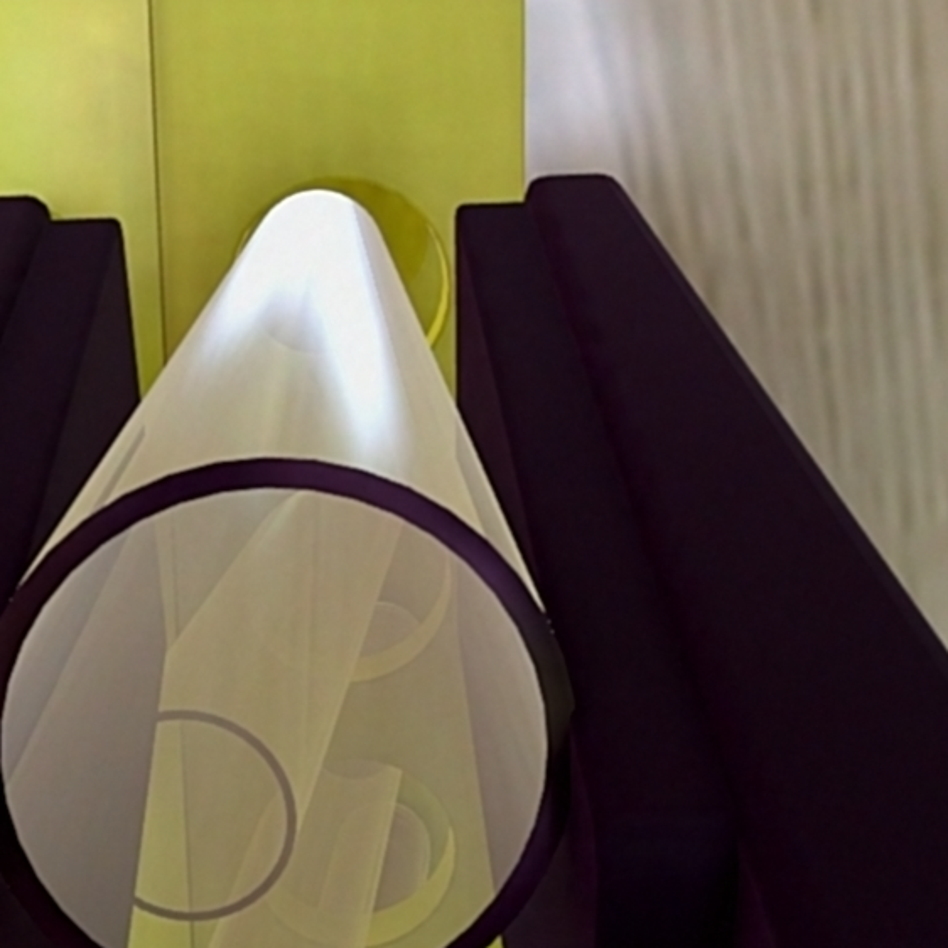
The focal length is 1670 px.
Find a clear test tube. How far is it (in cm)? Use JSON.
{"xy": [290, 611], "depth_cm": 7.4}
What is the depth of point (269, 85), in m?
0.172
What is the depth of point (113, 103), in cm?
24.6
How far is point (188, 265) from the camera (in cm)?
17.5
